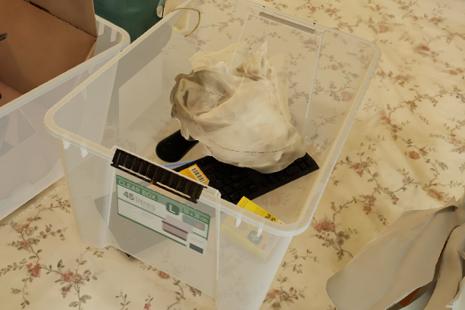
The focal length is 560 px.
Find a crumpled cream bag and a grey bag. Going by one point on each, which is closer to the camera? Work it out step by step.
Crumpled cream bag: at (257, 102), depth ≈ 96.9 cm
Grey bag: at (429, 297), depth ≈ 69.0 cm
Depths: 69.0 < 96.9
Answer: grey bag
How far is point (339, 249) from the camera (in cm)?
95.1
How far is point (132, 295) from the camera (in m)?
0.850
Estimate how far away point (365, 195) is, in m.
1.049
